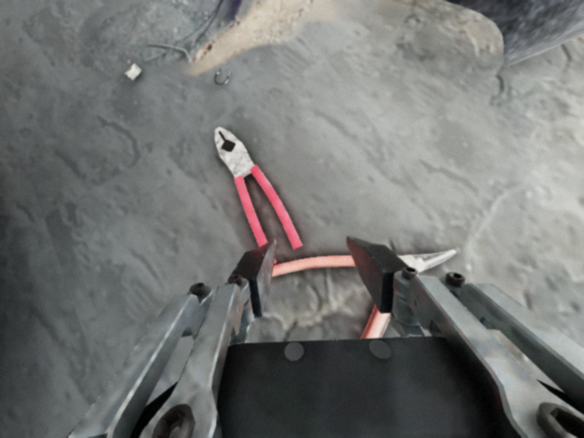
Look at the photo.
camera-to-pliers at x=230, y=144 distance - 20.5 cm
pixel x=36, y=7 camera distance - 26.7 cm
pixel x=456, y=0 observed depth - 14.0 cm
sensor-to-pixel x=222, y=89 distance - 22.9 cm
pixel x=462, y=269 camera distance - 18.4 cm
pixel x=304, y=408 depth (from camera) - 3.2 cm
